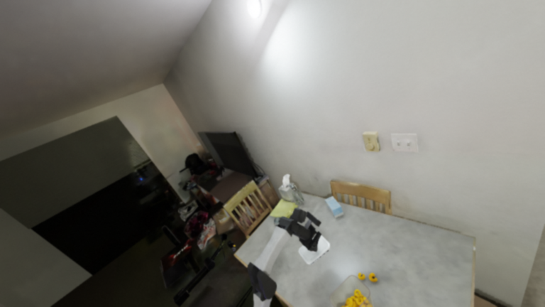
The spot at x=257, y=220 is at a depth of 194.2 centimeters.
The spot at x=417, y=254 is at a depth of 90.7 centimeters.
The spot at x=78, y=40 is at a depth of 113.8 centimeters.
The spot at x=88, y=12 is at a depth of 95.3 centimeters.
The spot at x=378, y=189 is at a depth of 118.0 centimeters.
